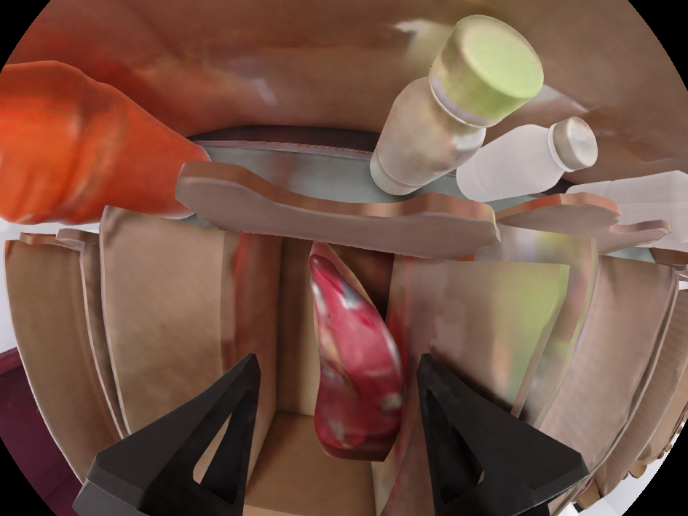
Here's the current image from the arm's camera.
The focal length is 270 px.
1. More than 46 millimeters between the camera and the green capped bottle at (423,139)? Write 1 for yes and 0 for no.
1
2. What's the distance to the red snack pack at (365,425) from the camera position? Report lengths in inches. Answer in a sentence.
In this image, the depth of the red snack pack at (365,425) is roughly 5.9 inches.
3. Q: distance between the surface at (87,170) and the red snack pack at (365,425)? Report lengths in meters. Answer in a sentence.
distance from the surface at (87,170) to the red snack pack at (365,425) is roughly 0.220 meters
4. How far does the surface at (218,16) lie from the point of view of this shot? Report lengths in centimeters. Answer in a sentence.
The surface at (218,16) has a depth from the camera of 8.0 centimeters.
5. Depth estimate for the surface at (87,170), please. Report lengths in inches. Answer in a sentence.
In this image, the depth of the surface at (87,170) is roughly 3.3 inches.
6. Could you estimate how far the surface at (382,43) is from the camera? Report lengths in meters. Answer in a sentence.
The surface at (382,43) is at a depth of 0.106 meters.
